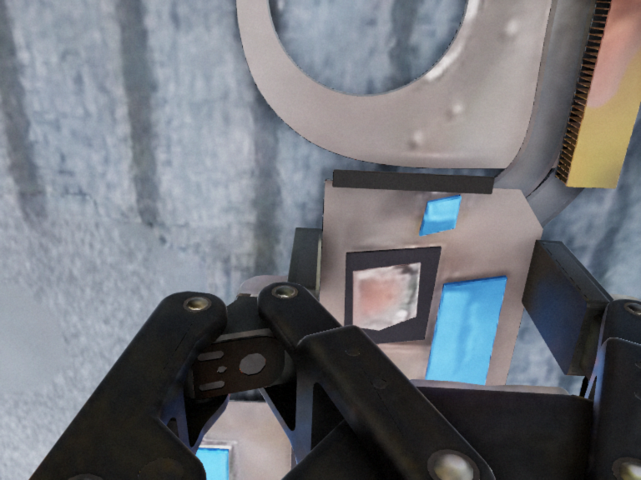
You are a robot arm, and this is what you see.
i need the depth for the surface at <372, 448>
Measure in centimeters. 8.1 cm.
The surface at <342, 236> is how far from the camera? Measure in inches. 6.4 in.
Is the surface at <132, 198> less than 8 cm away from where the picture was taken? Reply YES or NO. NO.
